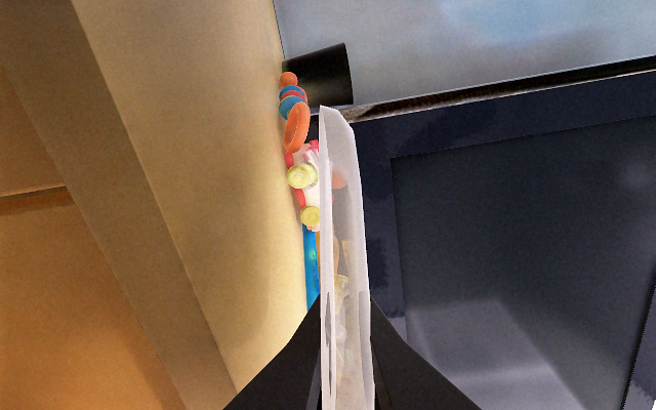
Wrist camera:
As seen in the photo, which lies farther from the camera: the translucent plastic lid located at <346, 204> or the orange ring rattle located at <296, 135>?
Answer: The orange ring rattle.
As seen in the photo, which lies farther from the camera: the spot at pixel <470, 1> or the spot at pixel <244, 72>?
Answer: The spot at pixel <470, 1>.
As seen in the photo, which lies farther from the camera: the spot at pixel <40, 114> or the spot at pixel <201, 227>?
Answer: The spot at pixel <201, 227>.
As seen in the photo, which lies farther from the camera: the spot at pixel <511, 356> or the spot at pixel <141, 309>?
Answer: The spot at pixel <511, 356>.
